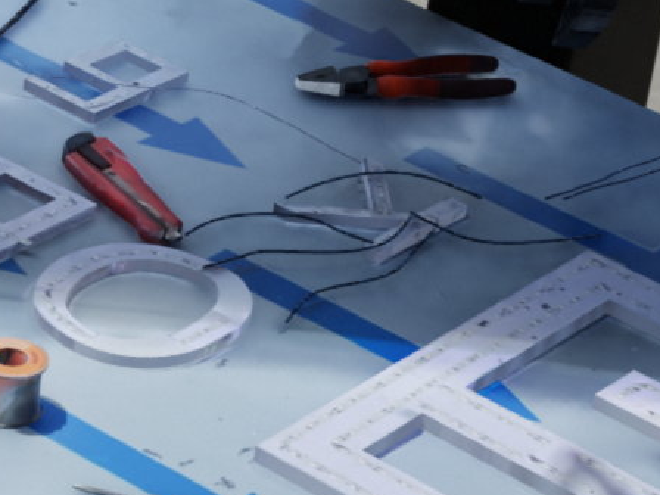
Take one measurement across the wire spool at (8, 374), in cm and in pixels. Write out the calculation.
Real span ≈ 5.9 cm
Edges: (2, 428), (13, 337)
Apparent span = √((13 − 2)² + (428 − 337)²) = 92 px
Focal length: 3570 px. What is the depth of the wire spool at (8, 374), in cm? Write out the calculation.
Depth = focal length × real span ÷ apparent span = 3570 × 5.9 ÷ 92 = 228.9 cm
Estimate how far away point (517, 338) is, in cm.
236.5
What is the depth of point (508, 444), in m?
2.25
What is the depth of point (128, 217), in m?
2.45
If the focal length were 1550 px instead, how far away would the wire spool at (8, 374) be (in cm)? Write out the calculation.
Depth = focal length × real span ÷ apparent span = 1550 × 5.9 ÷ 92 = 99.4 cm
